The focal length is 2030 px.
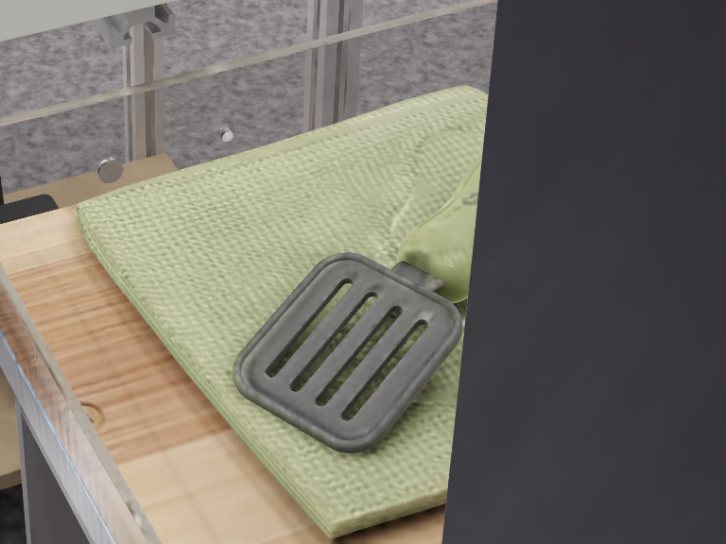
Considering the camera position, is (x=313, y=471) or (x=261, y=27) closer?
(x=313, y=471)

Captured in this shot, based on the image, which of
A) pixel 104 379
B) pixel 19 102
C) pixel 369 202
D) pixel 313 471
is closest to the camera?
pixel 313 471

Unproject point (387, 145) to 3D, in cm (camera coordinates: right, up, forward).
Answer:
(0.5, 2.8, 45.2)

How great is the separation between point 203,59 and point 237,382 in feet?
3.792

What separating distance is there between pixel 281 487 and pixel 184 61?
116.5 centimetres

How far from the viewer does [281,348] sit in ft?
1.291

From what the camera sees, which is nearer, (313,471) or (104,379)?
(313,471)

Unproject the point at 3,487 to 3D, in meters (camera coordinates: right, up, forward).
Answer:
(-0.192, -0.115, 1.082)

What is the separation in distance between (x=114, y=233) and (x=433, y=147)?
76 millimetres

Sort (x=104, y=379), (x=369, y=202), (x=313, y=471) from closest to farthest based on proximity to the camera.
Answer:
(x=313, y=471), (x=104, y=379), (x=369, y=202)

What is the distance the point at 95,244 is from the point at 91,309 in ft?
0.057

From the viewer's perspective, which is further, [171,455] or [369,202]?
[369,202]

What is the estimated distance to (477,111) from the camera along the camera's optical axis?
46.4 cm

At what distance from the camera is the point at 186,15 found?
1.570 meters

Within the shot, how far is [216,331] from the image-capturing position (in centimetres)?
40.3

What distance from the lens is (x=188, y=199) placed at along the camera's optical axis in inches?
17.09

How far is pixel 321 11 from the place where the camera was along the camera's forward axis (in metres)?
0.960

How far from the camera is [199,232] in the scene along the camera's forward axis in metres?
0.426

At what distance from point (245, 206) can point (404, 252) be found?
4.4cm

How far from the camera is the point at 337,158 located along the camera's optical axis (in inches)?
17.64

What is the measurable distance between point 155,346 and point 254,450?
0.120ft

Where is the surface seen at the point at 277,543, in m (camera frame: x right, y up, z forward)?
(-0.016, -0.050, 0.370)

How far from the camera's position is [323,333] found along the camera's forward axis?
39.4 centimetres
